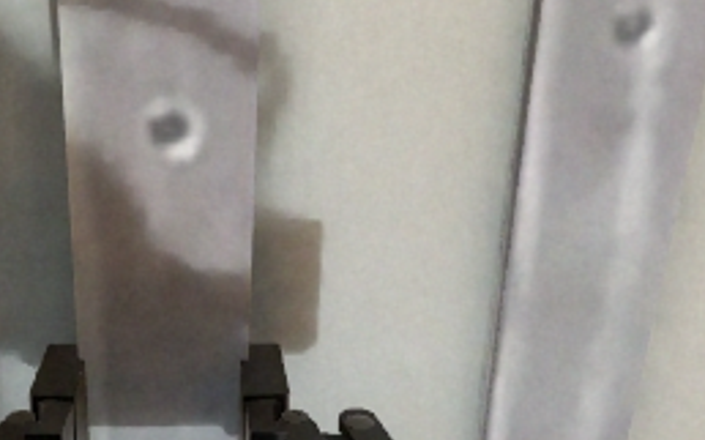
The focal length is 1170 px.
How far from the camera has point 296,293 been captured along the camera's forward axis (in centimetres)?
22.6

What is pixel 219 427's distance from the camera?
0.21 meters

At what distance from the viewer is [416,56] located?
0.679 ft

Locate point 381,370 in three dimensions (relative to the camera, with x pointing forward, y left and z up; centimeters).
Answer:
(23.6, -0.5, -3.0)

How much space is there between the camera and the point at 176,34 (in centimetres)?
17.6

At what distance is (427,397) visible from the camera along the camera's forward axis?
24.0 cm

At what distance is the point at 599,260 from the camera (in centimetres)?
22.3

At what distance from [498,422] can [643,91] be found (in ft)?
0.23

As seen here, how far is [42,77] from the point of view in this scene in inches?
7.91

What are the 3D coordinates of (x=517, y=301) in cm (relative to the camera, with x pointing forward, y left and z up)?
(22.6, -3.0, -1.5)

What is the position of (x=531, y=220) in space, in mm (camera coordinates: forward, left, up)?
(218, -32, 0)

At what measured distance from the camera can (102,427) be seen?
207mm

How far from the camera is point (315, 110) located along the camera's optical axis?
0.21 m
